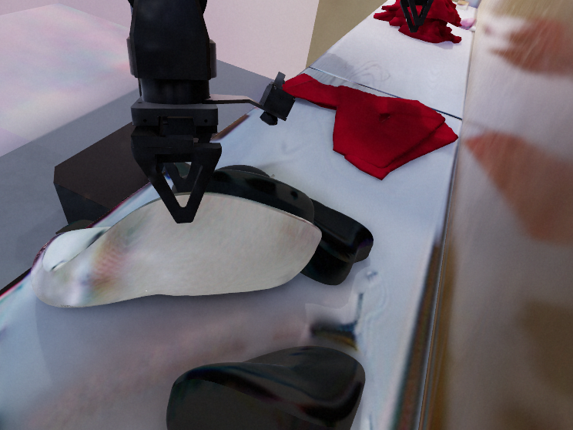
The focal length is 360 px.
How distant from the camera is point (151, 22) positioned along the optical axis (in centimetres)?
26.1

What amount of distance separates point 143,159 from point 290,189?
0.181 m

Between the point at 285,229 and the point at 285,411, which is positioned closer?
the point at 285,411

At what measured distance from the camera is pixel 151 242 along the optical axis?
1.189 ft

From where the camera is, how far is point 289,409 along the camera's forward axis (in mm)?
268

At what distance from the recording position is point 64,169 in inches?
49.90

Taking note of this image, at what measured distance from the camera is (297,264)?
422 millimetres

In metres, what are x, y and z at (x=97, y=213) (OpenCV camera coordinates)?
(-0.636, -0.004, 1.220)

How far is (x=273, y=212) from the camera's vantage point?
1.204ft

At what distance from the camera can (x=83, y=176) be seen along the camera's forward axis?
49.55 inches

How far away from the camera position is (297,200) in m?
0.411

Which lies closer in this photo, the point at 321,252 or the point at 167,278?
the point at 167,278

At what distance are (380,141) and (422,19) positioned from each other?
1.011 ft

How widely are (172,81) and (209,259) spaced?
17.2 centimetres

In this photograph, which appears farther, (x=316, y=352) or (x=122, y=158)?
(x=122, y=158)

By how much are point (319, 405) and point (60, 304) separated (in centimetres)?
28.2

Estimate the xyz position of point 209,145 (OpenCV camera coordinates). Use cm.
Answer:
(-6.3, -5.7, 29.4)
